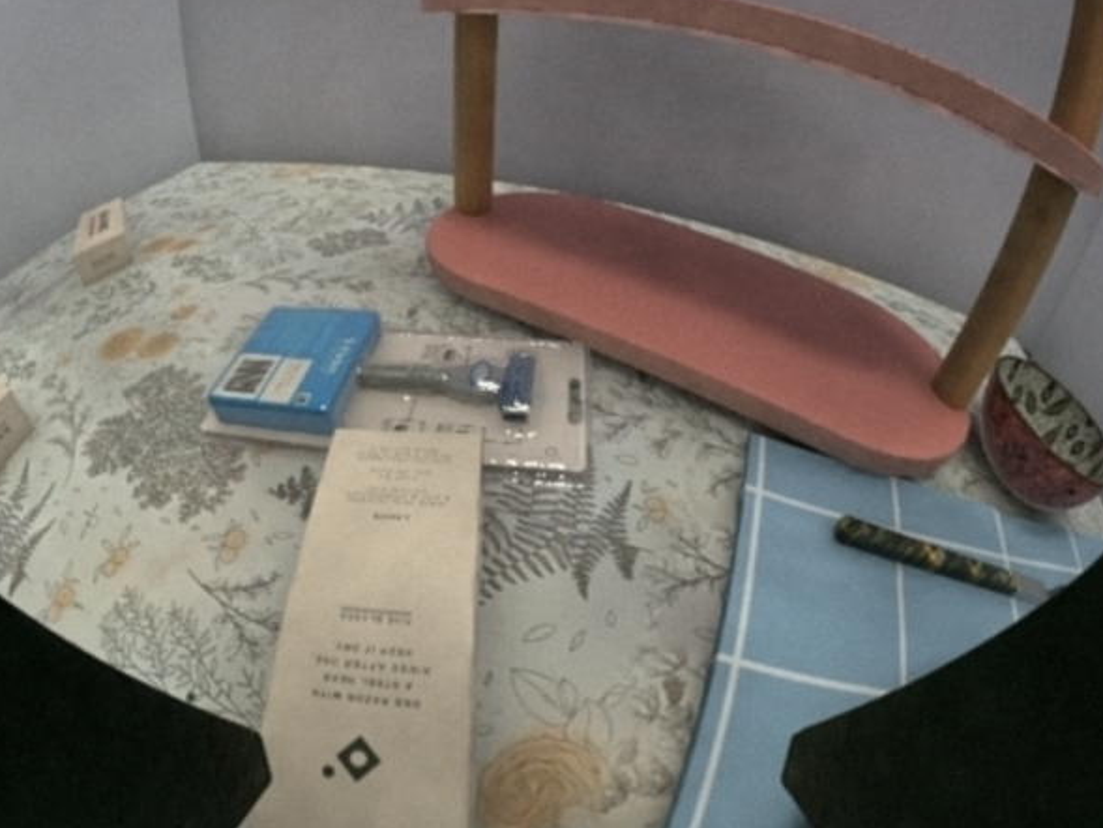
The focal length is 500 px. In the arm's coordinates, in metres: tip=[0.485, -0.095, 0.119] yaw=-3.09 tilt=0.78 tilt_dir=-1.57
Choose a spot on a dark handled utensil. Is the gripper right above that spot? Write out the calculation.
Dark handled utensil: at (879, 542)
Spot straight below the gripper: (509, 781)
Gap right in the image ≈ 0.156 m
Gap up in the image ≈ 0.076 m
Image right, in the arm's axes = (cos(yaw), sin(yaw)) = (cos(-3.09), sin(-3.09)) = (-0.999, -0.052)
Image up, in the arm's axes = (-sin(yaw), cos(yaw)) = (0.052, -0.999)
Move = gap right × image right + gap up × image up = 0.156 × (-0.999, -0.052) + 0.076 × (0.052, -0.999) = (-0.152, -0.084) m
Target = tip + move = (0.485, -0.095) + (-0.152, -0.084) = (0.333, -0.179) m
Distance to move = √((-0.152)² + (-0.084)²) = 0.174 m
Lined up (within 0.02 m)? 0.174 ≥ 0.02, so no
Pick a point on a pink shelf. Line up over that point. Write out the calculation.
Pink shelf: at (514, 246)
Spot straight below the gripper: (509, 781)
Gap right in the image ≈ -0.006 m
Gap up in the image ≈ 0.297 m
Image right, in the arm's axes = (cos(yaw), sin(yaw)) = (cos(-3.09), sin(-3.09)) = (-0.999, -0.052)
Image up, in the arm's axes = (-sin(yaw), cos(yaw)) = (0.052, -0.999)
Move = gap right × image right + gap up × image up = -0.006 × (-0.999, -0.052) + 0.297 × (0.052, -0.999) = (0.021, -0.296) m
Target = tip + move = (0.485, -0.095) + (0.021, -0.296) = (0.506, -0.391) m
Distance to move = √(0.021² + (-0.296)²) = 0.297 m
Lined up already (within 0.02 m)? 0.297 ≥ 0.02, so no
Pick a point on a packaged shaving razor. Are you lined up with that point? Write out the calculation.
Packaged shaving razor: at (515, 416)
Spot straight below the gripper: (509, 781)
Gap right in the image ≈ -0.001 m
Gap up in the image ≈ 0.144 m
Image right, in the arm's axes = (cos(yaw), sin(yaw)) = (cos(-3.09), sin(-3.09)) = (-0.999, -0.052)
Image up, in the arm's axes = (-sin(yaw), cos(yaw)) = (0.052, -0.999)
Move = gap right × image right + gap up × image up = -0.001 × (-0.999, -0.052) + 0.144 × (0.052, -0.999) = (0.008, -0.144) m
Target = tip + move = (0.485, -0.095) + (0.008, -0.144) = (0.493, -0.239) m
Distance to move = √(0.008² + (-0.144)²) = 0.144 m
Lined up (within 0.02 m)? 0.144 ≥ 0.02, so no
